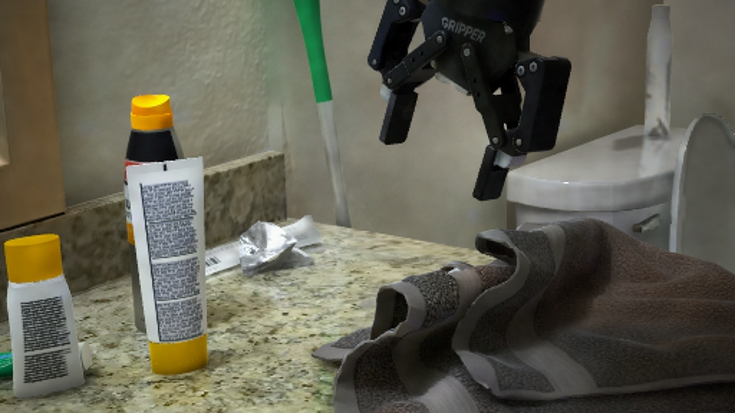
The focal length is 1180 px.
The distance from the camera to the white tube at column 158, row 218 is 86.8 centimetres.
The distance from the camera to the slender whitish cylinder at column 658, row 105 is 190.1 centimetres.
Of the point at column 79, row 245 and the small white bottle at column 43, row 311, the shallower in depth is the small white bottle at column 43, row 311.
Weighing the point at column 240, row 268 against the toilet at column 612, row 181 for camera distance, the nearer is the point at column 240, row 268.
